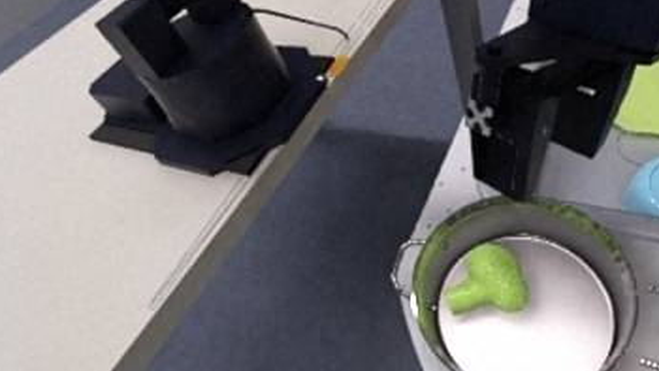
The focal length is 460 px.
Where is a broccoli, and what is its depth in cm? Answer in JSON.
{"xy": [490, 277], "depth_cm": 22.5}
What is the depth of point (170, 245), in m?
0.318
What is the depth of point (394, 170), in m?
1.016
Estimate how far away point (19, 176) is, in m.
0.437
